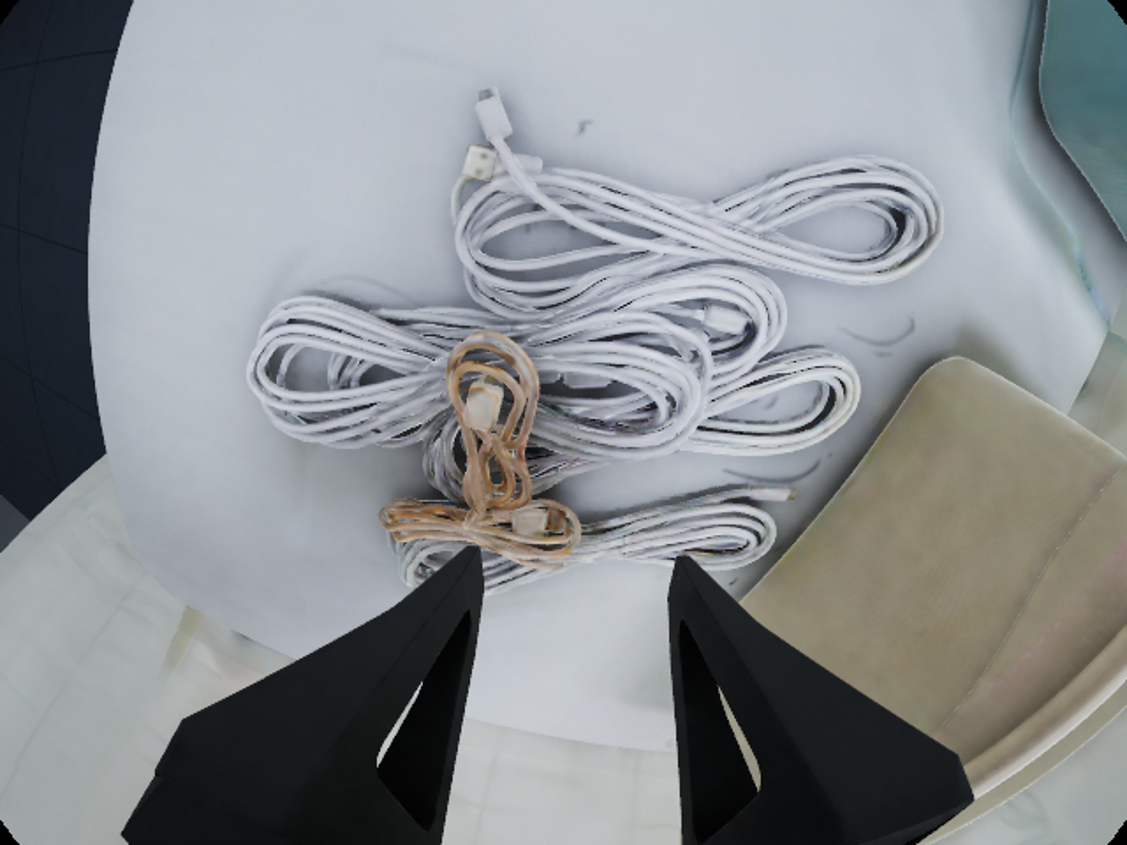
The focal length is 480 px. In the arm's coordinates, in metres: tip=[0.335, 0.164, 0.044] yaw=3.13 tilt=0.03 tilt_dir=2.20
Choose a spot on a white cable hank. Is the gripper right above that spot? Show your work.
White cable hank: at (853, 384)
Going straight down, the gripper lands at: (579, 391)
Error right in the image ≈ 0.114 m
Error up in the image ≈ 0.015 m
Image right, in the arm's axes = (cos(yaw), sin(yaw)) = (cos(3.13), sin(3.13)) = (-1.000, 0.012)
Image up, in the arm's axes = (-sin(yaw), cos(yaw)) = (-0.012, -1.000)
Move = error right × image right + error up × image up = 0.114 × (-1.000, 0.012) + 0.015 × (-0.012, -1.000) = (-0.114, -0.014) m
New position = tip + move = (0.335, 0.164) + (-0.114, -0.014) = (0.221, 0.150) m
Distance to move = √((-0.114)² + (-0.014)²) = 0.115 m
Lined up (within 0.02 m)? 0.115 ≥ 0.02, so no
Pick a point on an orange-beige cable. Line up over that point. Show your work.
Orange-beige cable: at (476, 486)
Going straight down, the gripper lands at: (579, 391)
Error right in the image ≈ -0.039 m
Error up in the image ≈ -0.026 m
Image right, in the arm's axes = (cos(yaw), sin(yaw)) = (cos(3.13), sin(3.13)) = (-1.000, 0.012)
Image up, in the arm's axes = (-sin(yaw), cos(yaw)) = (-0.012, -1.000)
Move = error right × image right + error up × image up = -0.039 × (-1.000, 0.012) + (-0.026) × (-0.012, -1.000) = (0.039, 0.026) m
New position = tip + move = (0.335, 0.164) + (0.039, 0.026) = (0.374, 0.190) m
Distance to move = √(0.039² + 0.026²) = 0.047 m
Lined up to begin with (within 0.02 m)? 0.047 ≥ 0.02, so no
